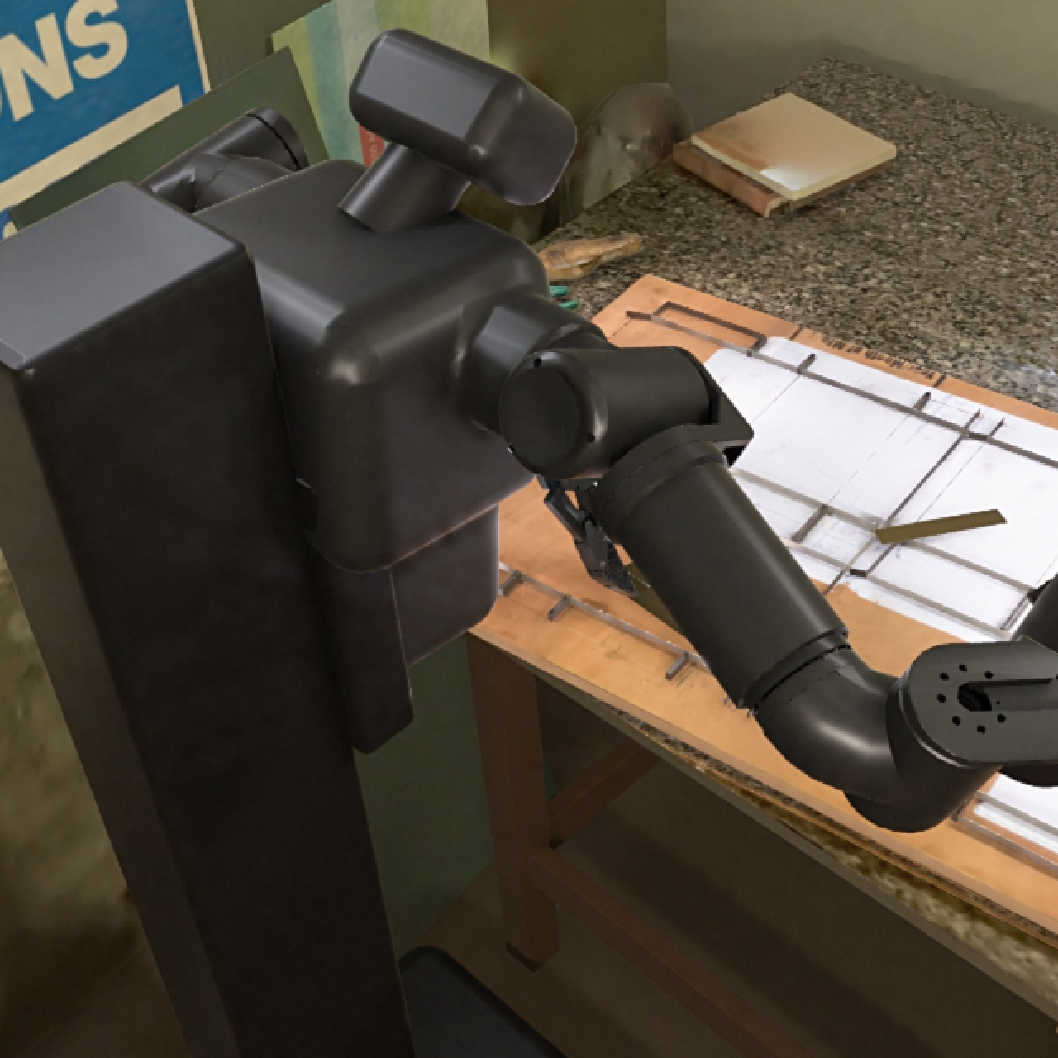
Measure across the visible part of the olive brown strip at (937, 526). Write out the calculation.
True size ≈ 13.1 cm
Endpoints: (876, 537), (1001, 515)
Size in the image = √((1001 − 876)² + (537 − 515)²) = 127 px
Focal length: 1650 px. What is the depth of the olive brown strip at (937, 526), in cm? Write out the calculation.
Distance = focal length × true size ÷ size in the image = 1650 × 13.1 ÷ 127 = 170.2 cm
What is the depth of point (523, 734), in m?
2.155
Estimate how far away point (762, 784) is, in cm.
143.9
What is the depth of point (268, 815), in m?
1.317
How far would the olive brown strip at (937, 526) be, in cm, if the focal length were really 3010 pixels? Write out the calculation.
Distance = focal length × true size ÷ size in the image = 3010 × 13.1 ÷ 127 = 310.5 cm
